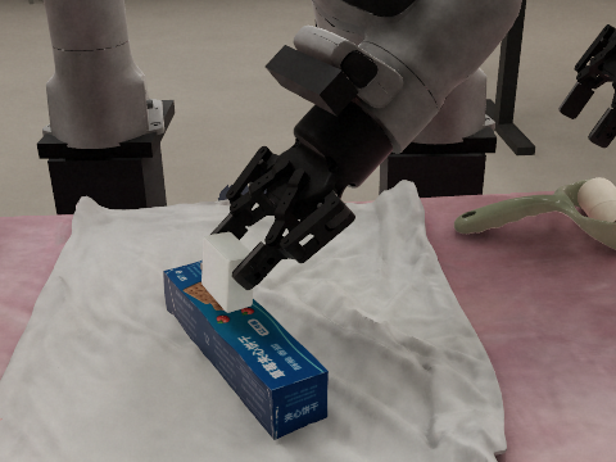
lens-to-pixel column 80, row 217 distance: 36 inches
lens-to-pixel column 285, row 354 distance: 24 inches
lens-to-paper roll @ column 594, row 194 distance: 36 inches
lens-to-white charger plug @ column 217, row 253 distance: 25 inches
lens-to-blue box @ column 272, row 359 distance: 24 inches
